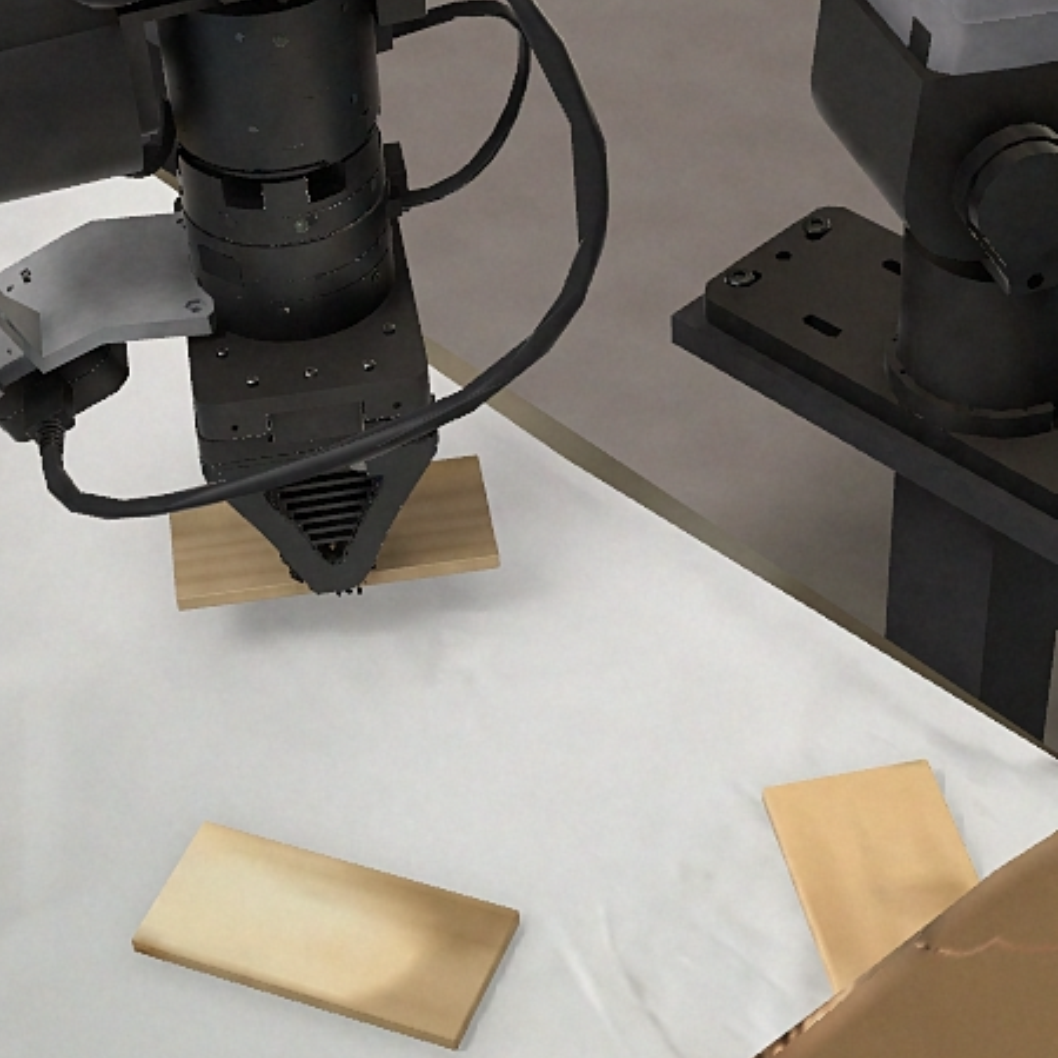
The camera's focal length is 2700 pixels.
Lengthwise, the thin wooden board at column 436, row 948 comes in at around 0.099 m.
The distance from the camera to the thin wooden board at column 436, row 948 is 0.743 m.
